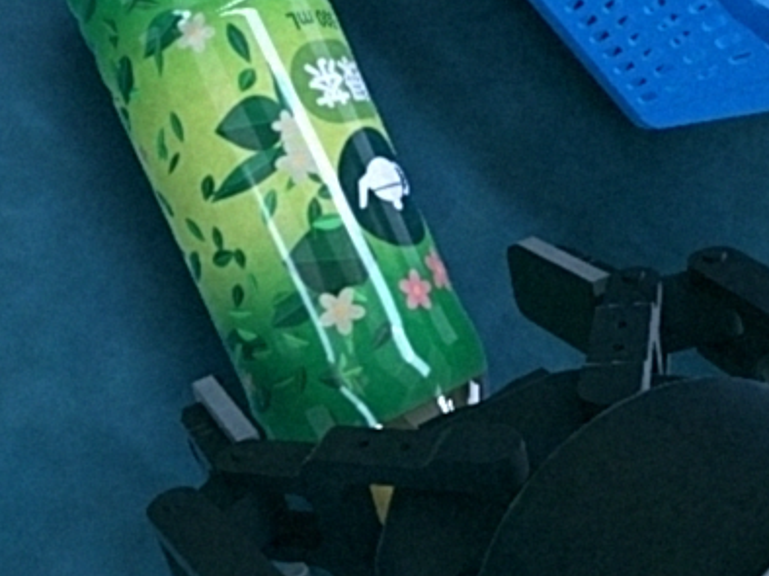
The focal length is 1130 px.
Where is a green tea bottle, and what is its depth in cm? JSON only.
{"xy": [283, 233], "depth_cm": 28.3}
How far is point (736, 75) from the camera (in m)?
0.358
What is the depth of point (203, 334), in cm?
33.3
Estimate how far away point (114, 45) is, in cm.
29.5
